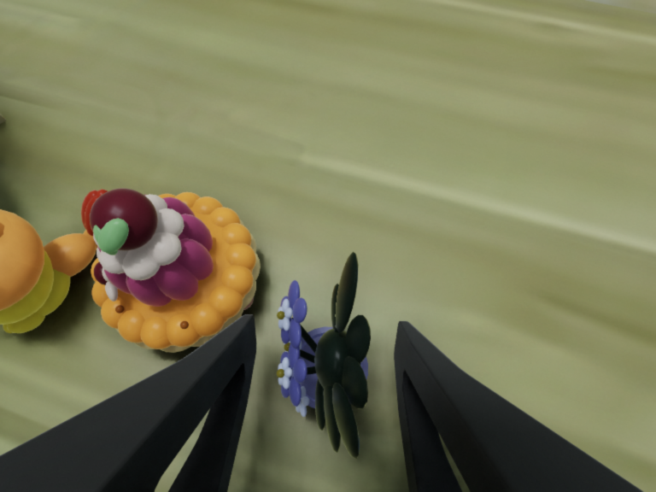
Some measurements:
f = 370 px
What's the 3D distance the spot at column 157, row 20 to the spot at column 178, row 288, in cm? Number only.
18.4

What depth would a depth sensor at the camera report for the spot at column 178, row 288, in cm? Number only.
10.9

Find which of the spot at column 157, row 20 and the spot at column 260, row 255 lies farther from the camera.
spot at column 157, row 20

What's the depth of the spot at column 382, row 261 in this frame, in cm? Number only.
15.3

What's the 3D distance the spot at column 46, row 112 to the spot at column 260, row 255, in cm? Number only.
13.7

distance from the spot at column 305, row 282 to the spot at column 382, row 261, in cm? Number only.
3.3

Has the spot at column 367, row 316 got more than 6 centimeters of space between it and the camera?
yes

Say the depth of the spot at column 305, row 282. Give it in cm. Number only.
15.0

